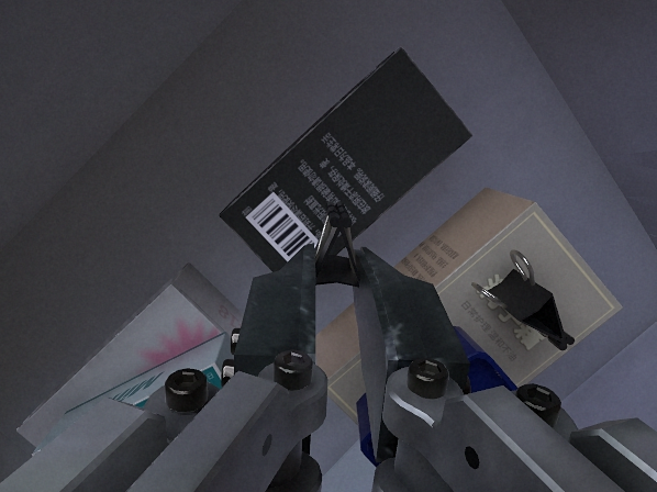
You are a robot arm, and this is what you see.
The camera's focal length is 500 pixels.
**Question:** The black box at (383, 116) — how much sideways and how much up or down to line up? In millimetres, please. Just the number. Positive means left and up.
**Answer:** [-17, 31]

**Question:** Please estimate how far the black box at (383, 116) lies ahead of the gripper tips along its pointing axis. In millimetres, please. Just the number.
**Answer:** 40

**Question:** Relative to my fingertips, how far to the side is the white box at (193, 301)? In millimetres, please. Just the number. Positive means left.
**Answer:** 48

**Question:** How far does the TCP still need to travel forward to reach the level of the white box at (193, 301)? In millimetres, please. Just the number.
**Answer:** 34

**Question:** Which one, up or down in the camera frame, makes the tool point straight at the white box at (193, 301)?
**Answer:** down

